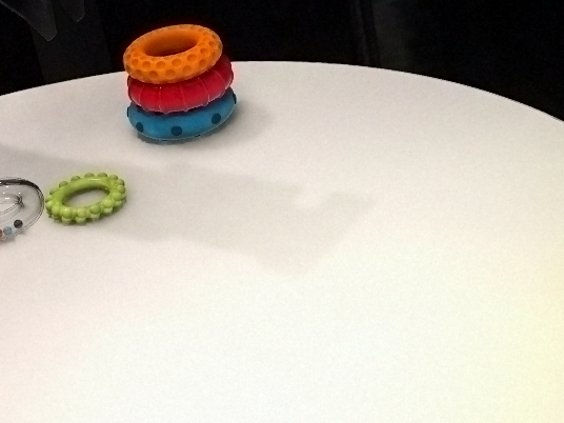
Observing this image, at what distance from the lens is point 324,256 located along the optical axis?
1.056m

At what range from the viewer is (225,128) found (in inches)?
49.59

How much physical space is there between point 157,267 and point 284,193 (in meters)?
0.131

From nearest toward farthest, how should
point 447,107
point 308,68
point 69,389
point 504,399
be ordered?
point 504,399 < point 69,389 < point 447,107 < point 308,68

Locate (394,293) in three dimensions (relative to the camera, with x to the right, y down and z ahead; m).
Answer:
(0.077, 0.057, 1.002)

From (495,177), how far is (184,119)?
0.280 m

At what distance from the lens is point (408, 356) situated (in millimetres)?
938

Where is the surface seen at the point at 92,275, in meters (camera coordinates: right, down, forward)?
(-0.144, 0.049, 1.082)

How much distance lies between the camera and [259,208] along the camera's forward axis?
1130 mm

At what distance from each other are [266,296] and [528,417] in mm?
228

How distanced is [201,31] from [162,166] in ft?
0.439

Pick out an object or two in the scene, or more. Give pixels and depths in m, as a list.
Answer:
- clear ring [16,223]: 1.139 m
- orange ring [188,66]: 1.217 m
- light green ring [76,183]: 1.193 m

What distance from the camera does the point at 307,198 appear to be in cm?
113.3

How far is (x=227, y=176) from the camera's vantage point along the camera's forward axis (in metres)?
1.184

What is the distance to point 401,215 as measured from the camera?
1090 mm

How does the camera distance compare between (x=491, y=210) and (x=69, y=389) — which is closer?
(x=69, y=389)

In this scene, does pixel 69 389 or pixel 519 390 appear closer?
pixel 519 390

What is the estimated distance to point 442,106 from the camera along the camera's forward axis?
1232 millimetres
